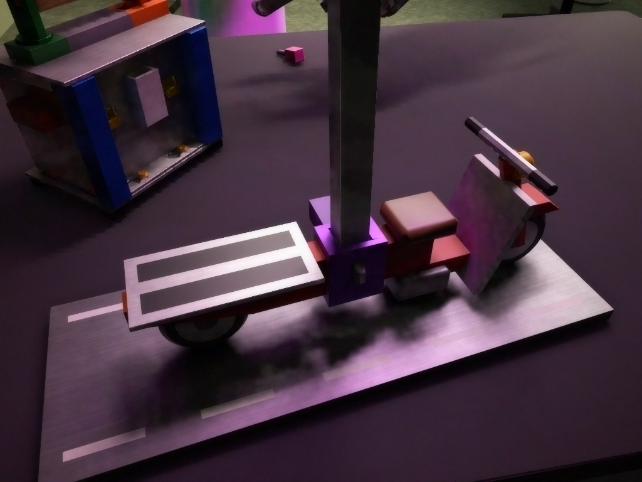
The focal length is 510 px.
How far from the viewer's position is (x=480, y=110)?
1.630 ft

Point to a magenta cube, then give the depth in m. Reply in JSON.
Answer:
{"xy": [294, 53], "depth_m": 0.575}

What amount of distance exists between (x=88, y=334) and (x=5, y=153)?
0.26 metres

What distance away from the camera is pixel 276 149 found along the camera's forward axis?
1.460 feet

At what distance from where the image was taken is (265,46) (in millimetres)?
633

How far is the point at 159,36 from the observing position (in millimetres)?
355

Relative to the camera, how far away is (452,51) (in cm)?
61.5

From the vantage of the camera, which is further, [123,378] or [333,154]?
[123,378]

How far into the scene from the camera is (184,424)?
0.24 metres

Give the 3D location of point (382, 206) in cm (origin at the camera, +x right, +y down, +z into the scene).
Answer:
(3.3, -1.9, 27.3)

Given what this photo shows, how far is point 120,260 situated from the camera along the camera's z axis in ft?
1.11

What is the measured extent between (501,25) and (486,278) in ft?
1.75

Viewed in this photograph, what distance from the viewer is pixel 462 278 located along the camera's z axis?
0.968 ft

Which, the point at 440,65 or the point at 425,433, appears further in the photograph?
the point at 440,65

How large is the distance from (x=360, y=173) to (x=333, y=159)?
0.046ft

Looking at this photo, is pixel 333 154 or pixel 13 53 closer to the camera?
pixel 333 154

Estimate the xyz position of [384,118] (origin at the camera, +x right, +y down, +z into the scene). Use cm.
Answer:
(6.1, -11.8, 48.7)

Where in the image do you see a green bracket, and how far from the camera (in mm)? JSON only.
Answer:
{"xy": [36, 32], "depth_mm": 312}

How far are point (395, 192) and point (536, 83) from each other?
26.3 centimetres
